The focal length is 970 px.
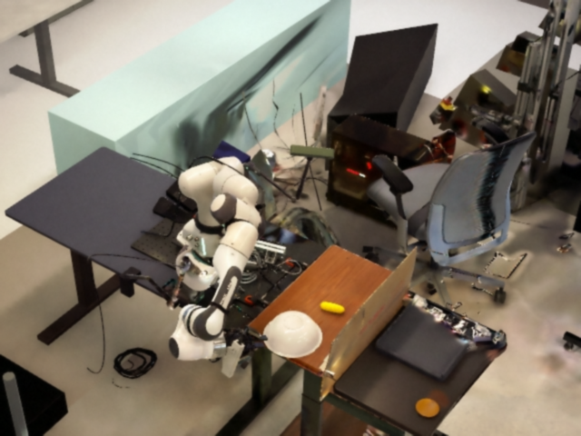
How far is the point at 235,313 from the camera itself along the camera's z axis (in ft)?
11.74

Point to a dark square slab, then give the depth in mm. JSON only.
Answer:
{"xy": [435, 345], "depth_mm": 3522}

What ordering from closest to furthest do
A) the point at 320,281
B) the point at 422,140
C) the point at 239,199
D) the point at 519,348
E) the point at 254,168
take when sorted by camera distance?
the point at 239,199 → the point at 320,281 → the point at 254,168 → the point at 519,348 → the point at 422,140

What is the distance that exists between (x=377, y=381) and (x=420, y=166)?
1545mm

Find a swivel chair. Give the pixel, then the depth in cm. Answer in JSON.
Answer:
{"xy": [457, 217], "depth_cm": 413.7}

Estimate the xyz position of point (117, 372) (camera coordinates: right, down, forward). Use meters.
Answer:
(-0.768, 0.688, 4.299)

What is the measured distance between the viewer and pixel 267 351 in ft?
12.97

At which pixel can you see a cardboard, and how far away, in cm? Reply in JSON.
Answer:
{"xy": [352, 332], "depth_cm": 334.0}

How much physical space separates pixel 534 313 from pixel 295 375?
4.024ft

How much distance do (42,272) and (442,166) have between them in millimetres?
2036

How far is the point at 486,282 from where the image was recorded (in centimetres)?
466.0

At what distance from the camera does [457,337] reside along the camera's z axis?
3557 mm

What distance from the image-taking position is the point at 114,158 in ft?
14.23

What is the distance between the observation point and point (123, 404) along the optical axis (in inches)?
163.70

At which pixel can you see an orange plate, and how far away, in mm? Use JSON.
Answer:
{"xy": [427, 406], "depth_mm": 3316}

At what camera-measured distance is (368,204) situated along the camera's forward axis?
5156mm

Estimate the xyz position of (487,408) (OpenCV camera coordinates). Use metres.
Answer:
(0.852, 0.824, 4.192)

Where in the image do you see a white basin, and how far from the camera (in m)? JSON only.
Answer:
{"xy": [287, 337], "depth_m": 3.345}

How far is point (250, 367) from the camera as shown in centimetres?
434.3

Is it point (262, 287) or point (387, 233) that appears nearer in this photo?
point (262, 287)

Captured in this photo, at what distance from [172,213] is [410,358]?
3.886 ft
